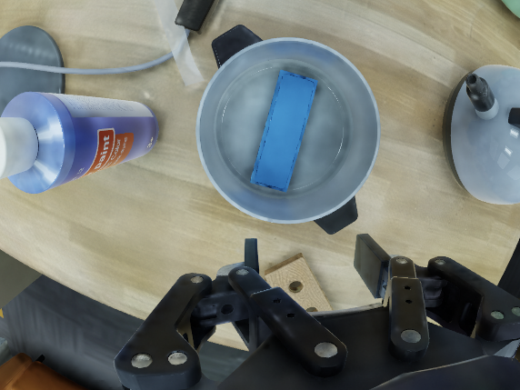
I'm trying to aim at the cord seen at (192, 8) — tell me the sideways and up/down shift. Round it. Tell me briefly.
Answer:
Approximately 3 in left and 7 in up.
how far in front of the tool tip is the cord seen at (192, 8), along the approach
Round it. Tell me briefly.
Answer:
3 in in the pointing direction.
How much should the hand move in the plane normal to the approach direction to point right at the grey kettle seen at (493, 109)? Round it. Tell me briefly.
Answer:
It's 6 in right and 4 in up.
